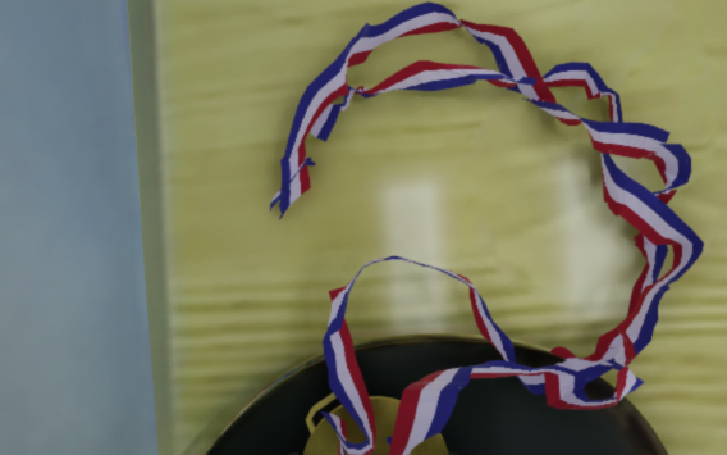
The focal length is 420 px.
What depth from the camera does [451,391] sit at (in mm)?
87

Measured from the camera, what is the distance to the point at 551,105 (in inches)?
4.92

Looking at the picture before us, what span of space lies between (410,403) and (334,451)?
3.5 cm

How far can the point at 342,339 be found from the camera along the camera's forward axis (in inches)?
4.29

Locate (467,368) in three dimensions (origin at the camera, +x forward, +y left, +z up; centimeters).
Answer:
(9.6, -2.4, -3.3)

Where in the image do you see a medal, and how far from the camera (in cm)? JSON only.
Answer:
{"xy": [510, 51], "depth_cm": 12.3}

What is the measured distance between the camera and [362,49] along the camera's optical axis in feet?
0.43

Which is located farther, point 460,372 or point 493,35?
point 493,35

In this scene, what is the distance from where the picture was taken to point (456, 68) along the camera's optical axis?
0.389 ft

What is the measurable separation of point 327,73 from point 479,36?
52 millimetres

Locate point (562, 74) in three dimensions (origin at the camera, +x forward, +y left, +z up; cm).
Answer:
(12.6, -6.1, 4.6)

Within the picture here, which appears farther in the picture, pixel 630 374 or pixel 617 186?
pixel 617 186

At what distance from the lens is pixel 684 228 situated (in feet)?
0.37

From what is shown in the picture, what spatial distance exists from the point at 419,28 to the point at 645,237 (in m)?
0.10

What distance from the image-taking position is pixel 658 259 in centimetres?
12.3

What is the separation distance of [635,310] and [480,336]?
0.04 m

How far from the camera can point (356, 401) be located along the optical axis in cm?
10.3
